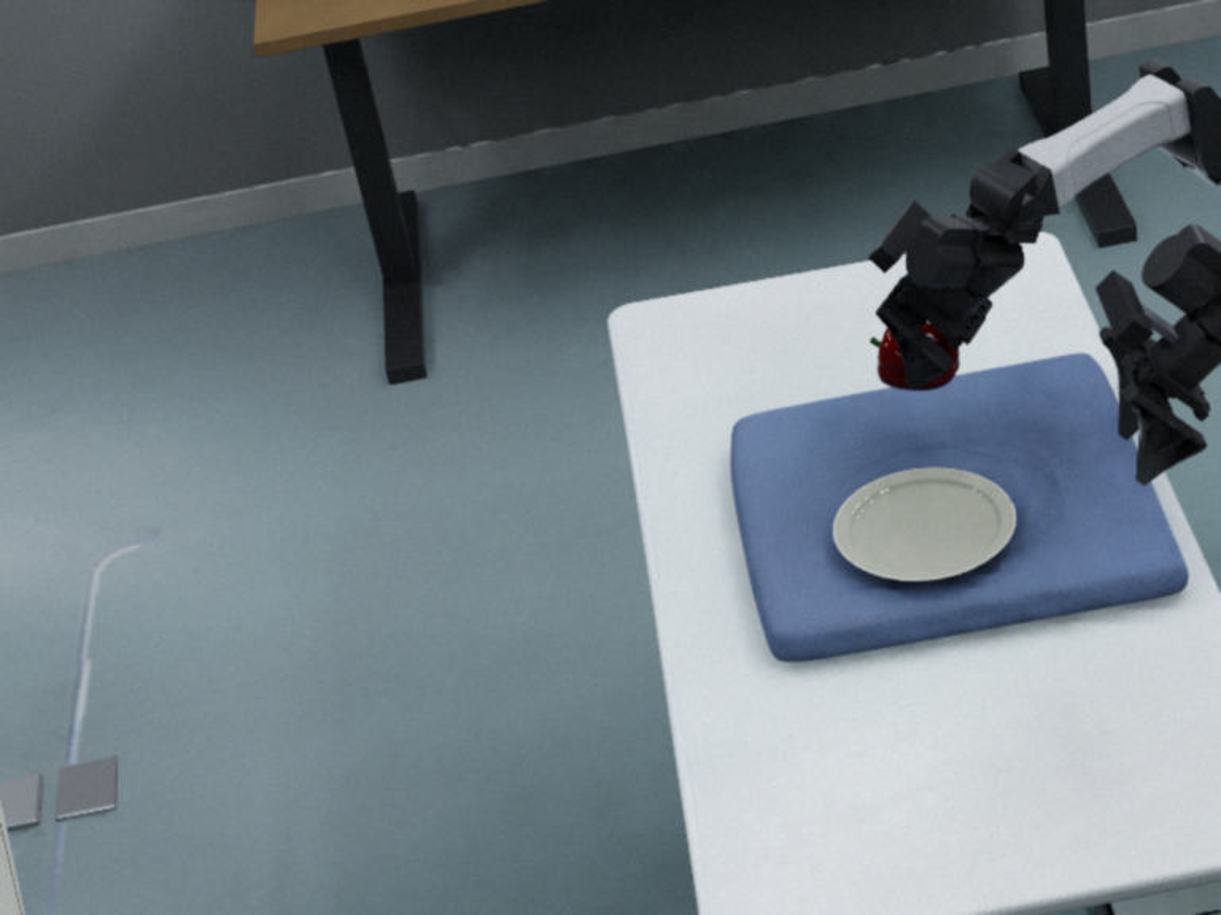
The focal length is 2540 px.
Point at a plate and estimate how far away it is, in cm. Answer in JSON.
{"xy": [903, 540], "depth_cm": 271.5}
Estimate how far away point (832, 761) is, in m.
2.536
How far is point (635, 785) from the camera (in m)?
3.631
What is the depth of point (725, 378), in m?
3.120
